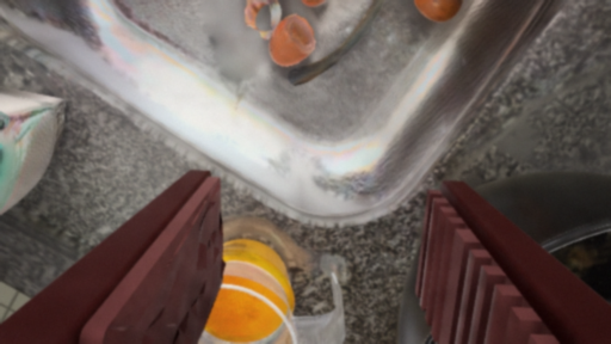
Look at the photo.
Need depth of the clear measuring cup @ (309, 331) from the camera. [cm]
29.2 cm
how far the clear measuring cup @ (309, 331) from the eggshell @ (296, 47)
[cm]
26.3 cm
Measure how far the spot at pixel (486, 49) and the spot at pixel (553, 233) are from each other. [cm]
22.6 cm
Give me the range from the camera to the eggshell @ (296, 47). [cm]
41.9 cm
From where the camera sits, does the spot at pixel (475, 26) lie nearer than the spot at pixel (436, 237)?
nope
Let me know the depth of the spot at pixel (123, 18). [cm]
45.3 cm
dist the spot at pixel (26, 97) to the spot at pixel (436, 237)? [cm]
33.5 cm
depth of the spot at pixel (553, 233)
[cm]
18.4 cm
